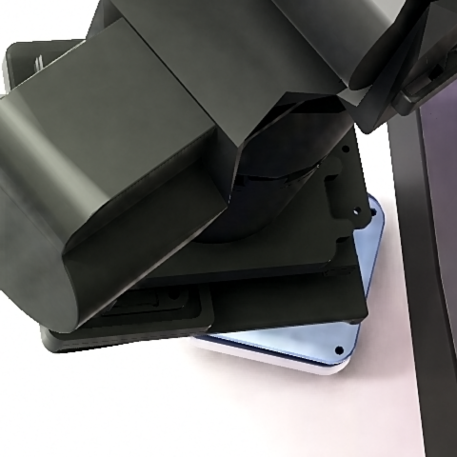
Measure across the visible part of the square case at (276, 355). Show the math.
Actual size ≈ 6.0 cm
Edge pixels: (193, 345), (345, 365)
Size in pixels = √((345 - 193)² + (365 - 345)²) = 153 px
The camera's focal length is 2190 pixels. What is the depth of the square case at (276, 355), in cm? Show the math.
Depth = focal length × actual size / size in pixels = 2190 × 6.0 / 153 = 85.9 cm
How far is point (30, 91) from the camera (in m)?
0.51
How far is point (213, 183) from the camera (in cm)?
54.0
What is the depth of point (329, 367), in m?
0.82
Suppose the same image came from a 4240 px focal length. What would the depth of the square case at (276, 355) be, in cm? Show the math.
Depth = focal length × actual size / size in pixels = 4240 × 6.0 / 153 = 166.3 cm
